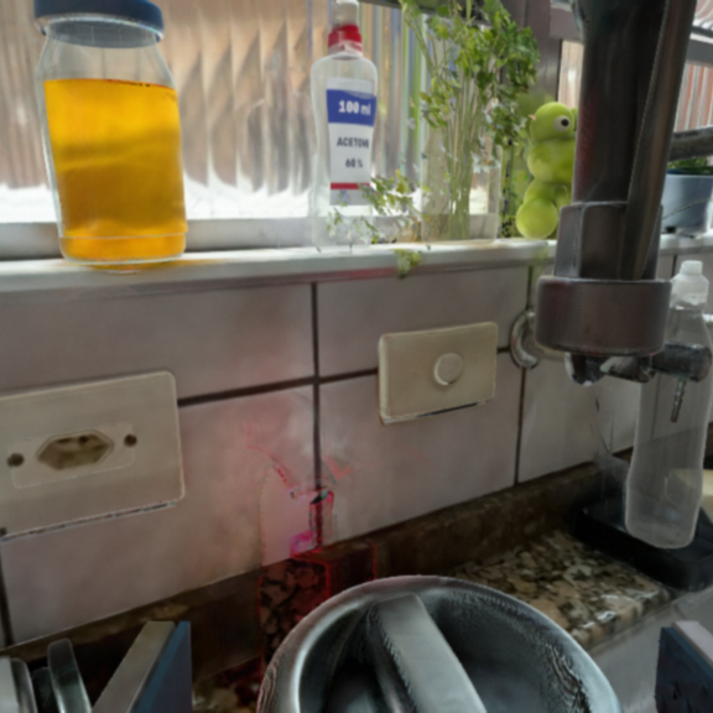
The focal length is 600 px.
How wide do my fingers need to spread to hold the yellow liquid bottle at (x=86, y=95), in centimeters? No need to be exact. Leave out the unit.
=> 7
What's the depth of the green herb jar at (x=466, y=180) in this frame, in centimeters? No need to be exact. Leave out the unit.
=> 44
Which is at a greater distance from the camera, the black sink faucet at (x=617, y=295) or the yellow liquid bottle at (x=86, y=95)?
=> yellow liquid bottle
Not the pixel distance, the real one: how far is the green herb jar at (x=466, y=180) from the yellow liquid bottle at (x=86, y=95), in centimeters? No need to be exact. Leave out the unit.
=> 26
